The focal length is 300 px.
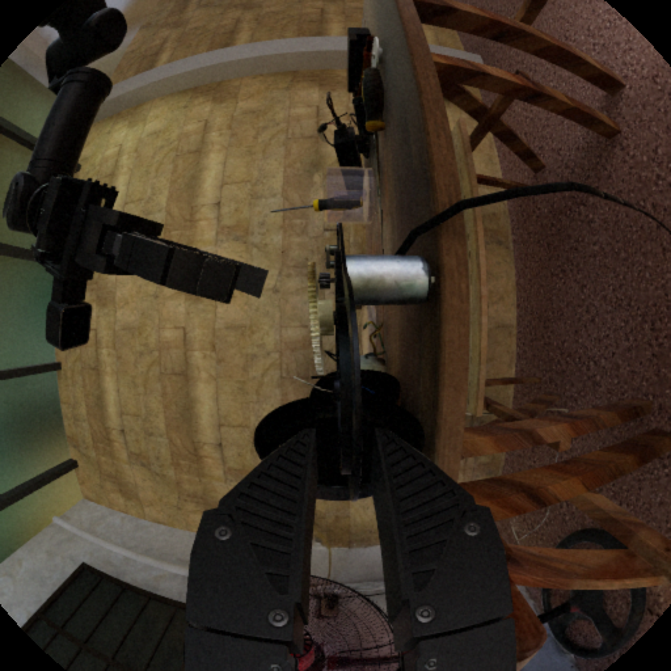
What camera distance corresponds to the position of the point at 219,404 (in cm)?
121.4

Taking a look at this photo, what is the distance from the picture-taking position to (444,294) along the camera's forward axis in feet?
0.60

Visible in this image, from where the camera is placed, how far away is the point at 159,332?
1.20 m

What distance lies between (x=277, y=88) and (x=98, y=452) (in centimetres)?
224.1

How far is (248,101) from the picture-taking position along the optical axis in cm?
116.2

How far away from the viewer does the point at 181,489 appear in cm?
123.1

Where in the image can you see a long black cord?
(556, 189)

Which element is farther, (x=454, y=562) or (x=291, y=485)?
(x=291, y=485)

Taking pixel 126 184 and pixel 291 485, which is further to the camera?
pixel 126 184

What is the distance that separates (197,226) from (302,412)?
1.24 m

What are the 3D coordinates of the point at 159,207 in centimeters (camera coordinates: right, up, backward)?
(-86.5, 62.7, -118.3)

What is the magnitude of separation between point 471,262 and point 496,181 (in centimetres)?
49.5

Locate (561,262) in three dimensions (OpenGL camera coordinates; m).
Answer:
(0.826, 0.266, -0.840)

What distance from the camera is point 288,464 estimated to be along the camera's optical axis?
8.9 cm

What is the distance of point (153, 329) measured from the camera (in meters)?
1.20

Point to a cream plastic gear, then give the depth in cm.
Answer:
[323, 319], 17.0 cm

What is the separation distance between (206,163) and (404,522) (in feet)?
5.11

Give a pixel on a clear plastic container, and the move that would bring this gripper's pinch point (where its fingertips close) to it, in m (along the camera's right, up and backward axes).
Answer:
[345, 207], offset (0.014, 0.271, -0.377)

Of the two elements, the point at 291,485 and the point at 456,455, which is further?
the point at 456,455

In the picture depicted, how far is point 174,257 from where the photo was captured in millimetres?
160

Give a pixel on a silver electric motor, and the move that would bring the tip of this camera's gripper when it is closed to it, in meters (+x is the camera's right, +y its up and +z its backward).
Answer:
[414, 275], offset (0.049, 0.086, -0.079)

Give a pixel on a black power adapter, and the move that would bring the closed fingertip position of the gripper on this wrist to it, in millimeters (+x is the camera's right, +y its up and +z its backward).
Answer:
[345,153], offset (15, 393, -383)
